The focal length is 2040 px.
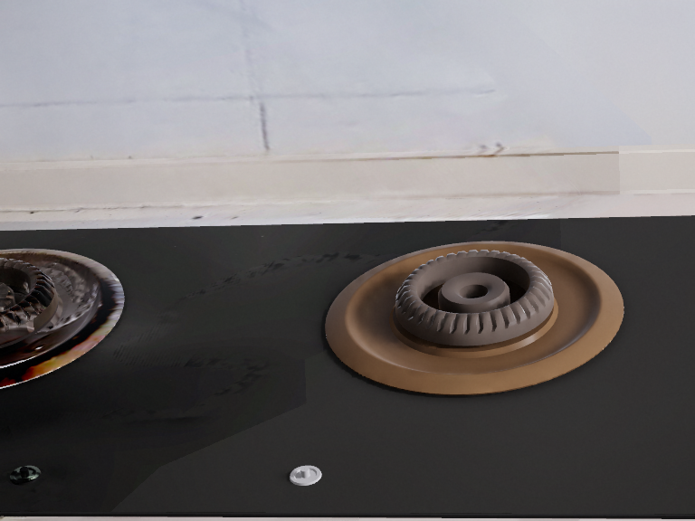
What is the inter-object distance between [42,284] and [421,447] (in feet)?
1.21

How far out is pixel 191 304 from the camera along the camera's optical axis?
5.261ft

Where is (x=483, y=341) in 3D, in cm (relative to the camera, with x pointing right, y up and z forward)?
(9.9, -5.9, 148.8)

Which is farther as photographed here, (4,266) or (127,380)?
(4,266)

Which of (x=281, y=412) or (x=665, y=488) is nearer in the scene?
(x=665, y=488)

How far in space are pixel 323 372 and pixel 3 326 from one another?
255mm

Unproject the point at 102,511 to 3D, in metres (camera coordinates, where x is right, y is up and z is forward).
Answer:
(-0.165, -0.169, 1.371)

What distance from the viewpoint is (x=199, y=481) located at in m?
1.39

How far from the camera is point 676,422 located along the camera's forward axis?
4.566ft

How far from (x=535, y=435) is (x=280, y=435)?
0.18 meters

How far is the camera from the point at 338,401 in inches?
57.46

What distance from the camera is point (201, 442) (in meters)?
1.43

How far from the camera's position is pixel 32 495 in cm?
139.7

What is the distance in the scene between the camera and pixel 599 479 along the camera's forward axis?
134.4 centimetres

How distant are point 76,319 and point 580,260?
1.304 ft

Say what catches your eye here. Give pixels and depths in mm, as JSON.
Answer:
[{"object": "burner", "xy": [488, 310], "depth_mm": 1515}]

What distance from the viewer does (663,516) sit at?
1.30m

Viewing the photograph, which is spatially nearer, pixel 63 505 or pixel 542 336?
pixel 63 505
